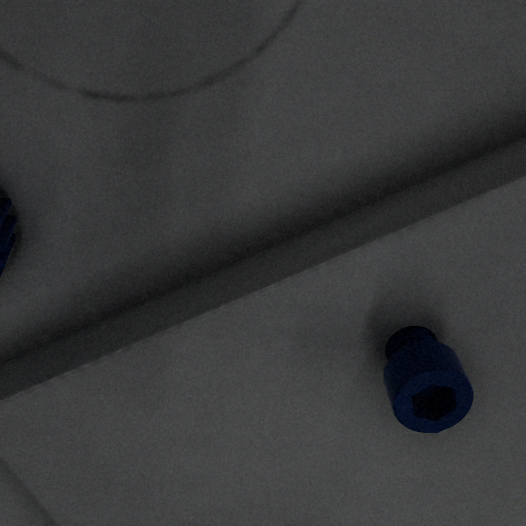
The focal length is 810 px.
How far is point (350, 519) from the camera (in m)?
0.160
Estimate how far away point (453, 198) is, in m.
0.129
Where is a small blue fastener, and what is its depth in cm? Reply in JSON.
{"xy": [435, 371], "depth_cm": 12.4}
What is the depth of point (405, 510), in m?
0.159
